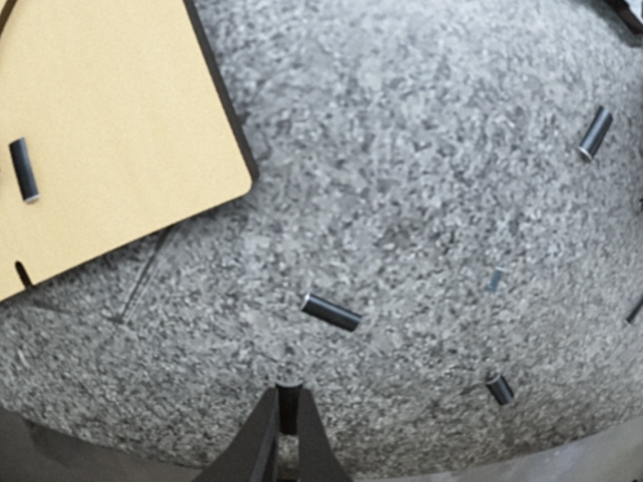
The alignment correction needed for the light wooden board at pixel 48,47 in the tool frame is 8.9 centimetres to the left and 11.3 centimetres up.
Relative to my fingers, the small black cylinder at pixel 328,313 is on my right.
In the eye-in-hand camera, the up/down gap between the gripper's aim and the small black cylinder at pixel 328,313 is 0.6 centimetres up.
